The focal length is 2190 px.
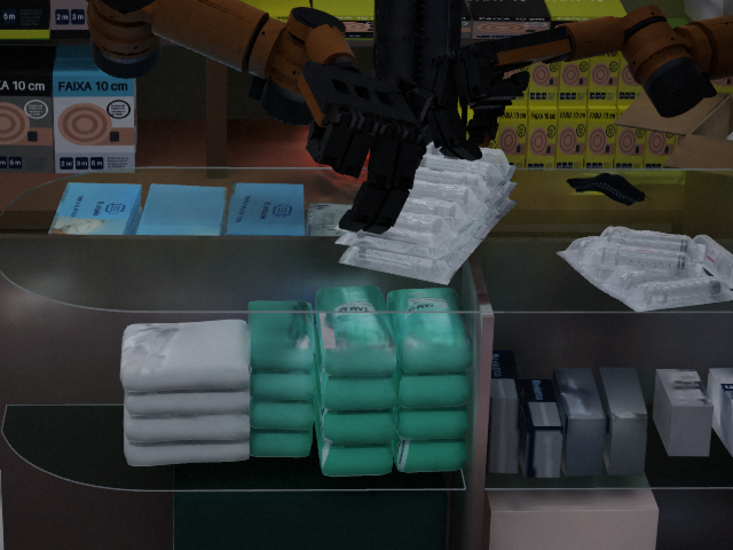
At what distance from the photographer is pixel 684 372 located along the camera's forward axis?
286.3 centimetres

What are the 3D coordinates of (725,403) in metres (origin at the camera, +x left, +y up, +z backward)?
(-0.463, -0.166, -2.824)

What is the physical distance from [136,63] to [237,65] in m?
0.18

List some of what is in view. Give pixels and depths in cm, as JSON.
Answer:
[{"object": "pale wrapped packs", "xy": [176, 389], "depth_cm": 270.1}]

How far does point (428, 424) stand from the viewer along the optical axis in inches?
106.66

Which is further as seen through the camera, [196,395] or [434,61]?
[434,61]

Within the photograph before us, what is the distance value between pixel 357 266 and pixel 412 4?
93.0 cm

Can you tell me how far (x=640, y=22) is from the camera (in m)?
2.98

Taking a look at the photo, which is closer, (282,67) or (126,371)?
(126,371)

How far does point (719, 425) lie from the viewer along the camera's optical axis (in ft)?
9.35

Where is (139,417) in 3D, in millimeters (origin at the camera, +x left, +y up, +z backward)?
(281, -176, -2711)

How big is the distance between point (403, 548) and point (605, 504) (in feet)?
0.86

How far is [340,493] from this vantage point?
9.114 ft

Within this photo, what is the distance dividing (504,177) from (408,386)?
0.37 m

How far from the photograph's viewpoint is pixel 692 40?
2994mm

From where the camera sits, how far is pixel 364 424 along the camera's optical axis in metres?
2.69

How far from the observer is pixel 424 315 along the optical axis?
8.898 ft
